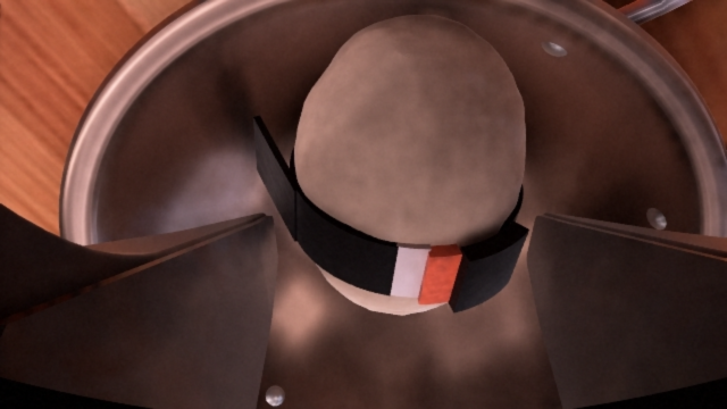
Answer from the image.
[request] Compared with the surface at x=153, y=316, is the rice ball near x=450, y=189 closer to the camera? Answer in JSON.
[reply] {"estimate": false}
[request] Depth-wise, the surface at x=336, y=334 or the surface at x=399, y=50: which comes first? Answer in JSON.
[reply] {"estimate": "surface at x=399, y=50"}
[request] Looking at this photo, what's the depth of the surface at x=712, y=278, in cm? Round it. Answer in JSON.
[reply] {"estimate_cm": 7}
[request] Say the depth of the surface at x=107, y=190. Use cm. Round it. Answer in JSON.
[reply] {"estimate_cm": 11}
